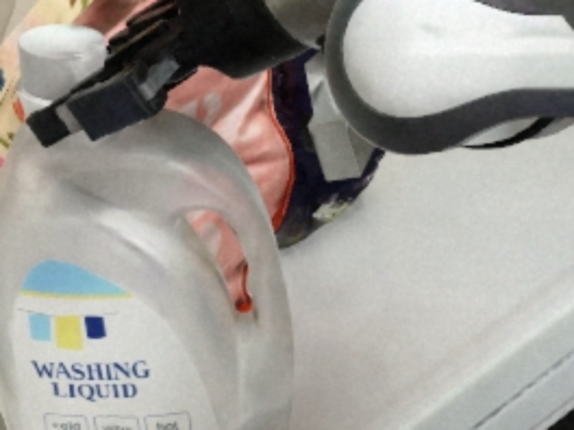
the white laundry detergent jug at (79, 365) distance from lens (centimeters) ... 138
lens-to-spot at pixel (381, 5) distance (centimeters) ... 111
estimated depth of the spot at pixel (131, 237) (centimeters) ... 135
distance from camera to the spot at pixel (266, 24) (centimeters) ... 125
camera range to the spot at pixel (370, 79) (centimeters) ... 111
